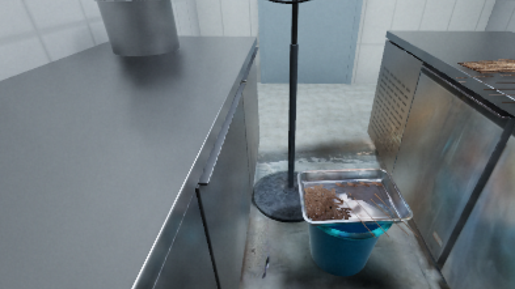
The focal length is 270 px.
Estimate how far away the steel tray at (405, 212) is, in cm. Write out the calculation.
True span ~ 39.5 cm
Edge pixels: (300, 198), (402, 195)
Apparent span = sqrt((402 - 300)**2 + (198 - 195)**2) = 102 px
Depth = focal length * true span / apparent span = 270 * 39.5 / 102 = 104.6 cm
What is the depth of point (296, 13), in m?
1.056
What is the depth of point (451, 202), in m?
1.003
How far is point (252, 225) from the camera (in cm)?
140.0
